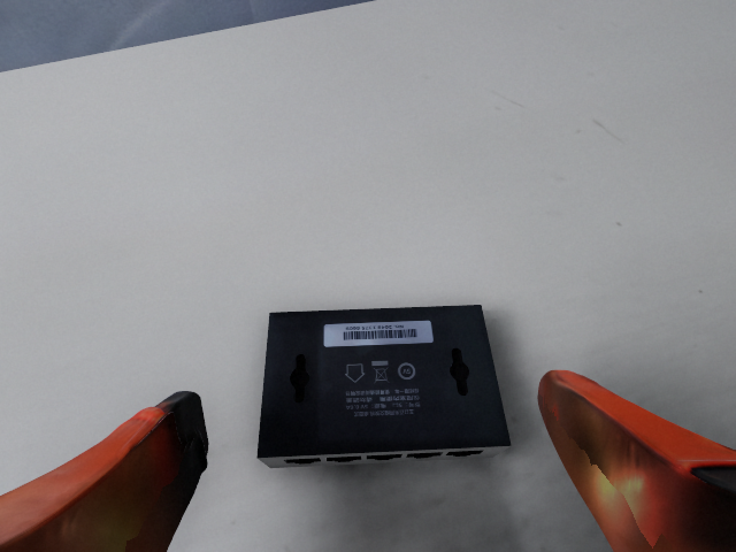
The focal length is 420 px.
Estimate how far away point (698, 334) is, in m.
0.183
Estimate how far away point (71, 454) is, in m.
0.155
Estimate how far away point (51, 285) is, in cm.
19.4
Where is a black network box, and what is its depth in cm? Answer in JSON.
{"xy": [352, 374], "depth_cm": 14.9}
